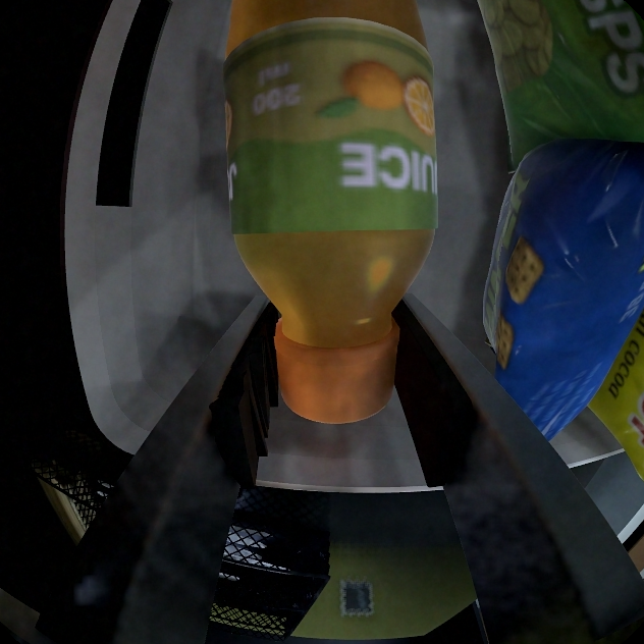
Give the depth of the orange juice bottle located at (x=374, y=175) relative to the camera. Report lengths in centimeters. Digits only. 4.2
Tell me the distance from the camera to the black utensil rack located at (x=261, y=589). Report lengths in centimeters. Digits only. 24.7
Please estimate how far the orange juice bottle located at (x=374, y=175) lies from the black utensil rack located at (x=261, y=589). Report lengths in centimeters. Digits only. 39.3
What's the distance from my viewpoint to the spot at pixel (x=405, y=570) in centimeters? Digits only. 23.8
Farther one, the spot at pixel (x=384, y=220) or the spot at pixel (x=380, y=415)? spot at pixel (x=380, y=415)
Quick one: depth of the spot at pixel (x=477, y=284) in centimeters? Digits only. 14.5
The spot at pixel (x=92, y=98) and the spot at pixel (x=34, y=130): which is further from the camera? spot at pixel (x=34, y=130)
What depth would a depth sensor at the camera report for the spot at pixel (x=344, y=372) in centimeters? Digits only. 6.1
